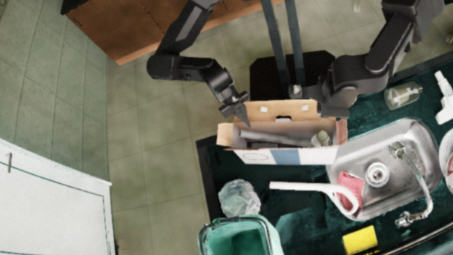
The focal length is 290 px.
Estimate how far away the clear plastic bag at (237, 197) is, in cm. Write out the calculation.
Real size ≈ 13.1 cm
Endpoints: (219, 199), (257, 195)
Size in the image = √((257 − 219)² + (199 − 195)²) = 38 px
Depth = focal length × real size ÷ size in the image = 290 × 13.1 ÷ 38 = 100.0 cm
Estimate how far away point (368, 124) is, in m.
0.96
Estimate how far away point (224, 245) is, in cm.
84.7
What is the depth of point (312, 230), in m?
0.88
